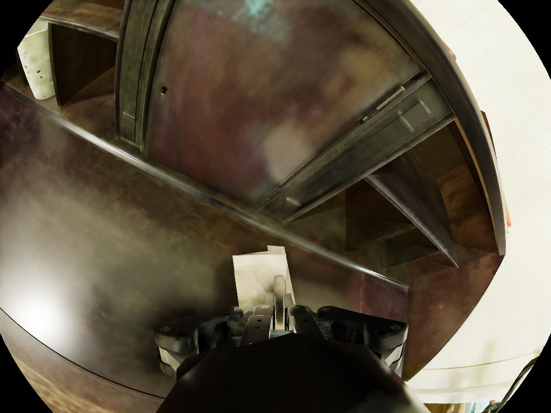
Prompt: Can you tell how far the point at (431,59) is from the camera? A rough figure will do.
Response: about 3 in

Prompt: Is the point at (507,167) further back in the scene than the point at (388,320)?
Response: yep

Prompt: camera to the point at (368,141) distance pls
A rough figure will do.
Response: about 6 in

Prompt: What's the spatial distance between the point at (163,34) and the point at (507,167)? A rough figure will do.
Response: about 33 in

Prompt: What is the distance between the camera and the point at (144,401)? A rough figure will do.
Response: about 4 in

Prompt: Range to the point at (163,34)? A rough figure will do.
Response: about 4 in

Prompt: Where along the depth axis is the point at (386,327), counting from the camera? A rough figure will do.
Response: about 3 in

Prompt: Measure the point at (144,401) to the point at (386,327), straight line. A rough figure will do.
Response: about 9 in

